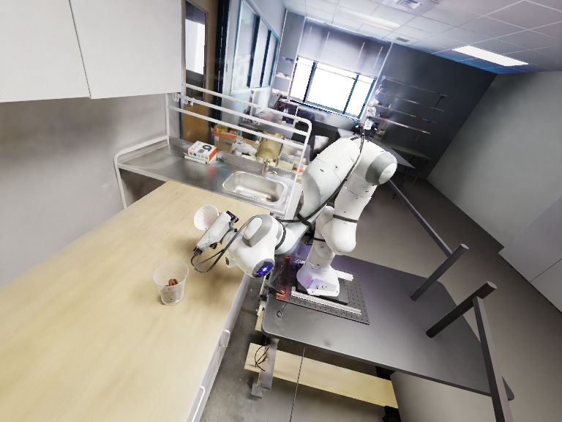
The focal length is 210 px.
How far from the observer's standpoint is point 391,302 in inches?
44.17

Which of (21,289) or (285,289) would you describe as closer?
(21,289)

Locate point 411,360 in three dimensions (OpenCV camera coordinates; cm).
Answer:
(55.7, 63.5, 88.8)

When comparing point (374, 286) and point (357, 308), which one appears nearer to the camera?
point (357, 308)

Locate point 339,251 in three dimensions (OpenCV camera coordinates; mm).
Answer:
(222, 155, 793)

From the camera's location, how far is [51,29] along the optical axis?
59.0 centimetres

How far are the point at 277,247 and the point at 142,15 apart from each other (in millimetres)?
1099

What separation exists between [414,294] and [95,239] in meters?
1.547

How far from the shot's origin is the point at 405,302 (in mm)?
1145

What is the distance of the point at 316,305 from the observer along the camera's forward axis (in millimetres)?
983

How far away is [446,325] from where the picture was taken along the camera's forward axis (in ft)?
3.073

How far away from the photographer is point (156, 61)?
1007 millimetres

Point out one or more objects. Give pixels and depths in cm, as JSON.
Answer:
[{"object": "transparent cup", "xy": [178, 267], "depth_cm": 68.8}]

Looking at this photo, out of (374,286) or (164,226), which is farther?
(374,286)

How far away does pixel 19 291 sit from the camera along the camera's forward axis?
0.609 metres

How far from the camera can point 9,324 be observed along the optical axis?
542mm

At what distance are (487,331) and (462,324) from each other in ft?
1.769

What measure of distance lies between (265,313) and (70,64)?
1115 mm
